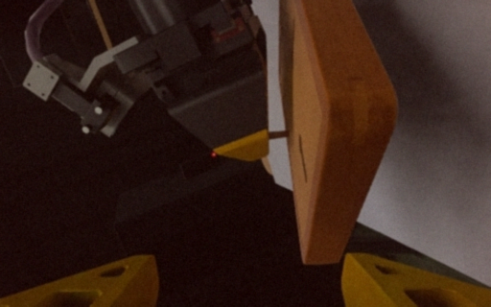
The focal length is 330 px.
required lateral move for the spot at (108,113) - left
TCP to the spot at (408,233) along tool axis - 14 cm
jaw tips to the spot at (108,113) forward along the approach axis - 12 cm
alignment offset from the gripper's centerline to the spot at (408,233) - 13 cm to the right; 11 cm down
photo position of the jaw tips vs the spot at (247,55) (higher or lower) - lower
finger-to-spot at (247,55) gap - 12 cm
